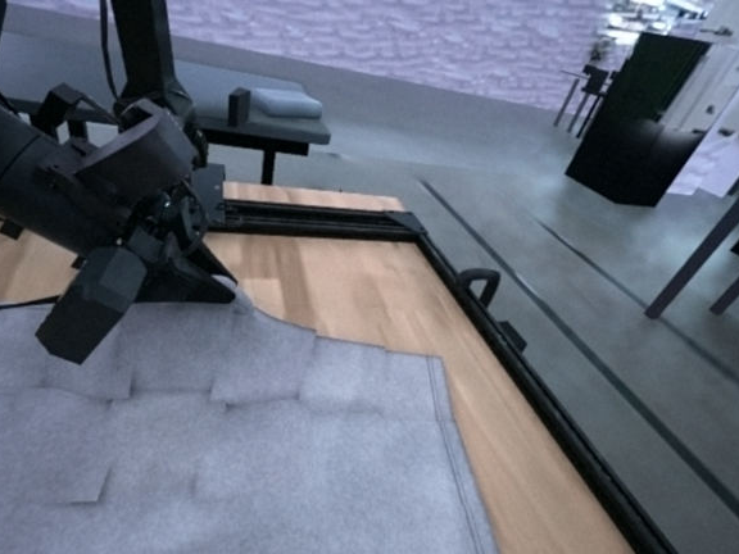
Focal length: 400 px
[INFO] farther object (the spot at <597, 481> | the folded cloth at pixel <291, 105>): folded cloth at pixel <291, 105>
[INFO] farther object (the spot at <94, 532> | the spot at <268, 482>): spot at <268, 482>
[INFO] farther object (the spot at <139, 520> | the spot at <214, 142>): spot at <214, 142>
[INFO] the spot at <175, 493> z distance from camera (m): 0.27
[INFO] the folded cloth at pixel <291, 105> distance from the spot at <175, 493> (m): 1.11
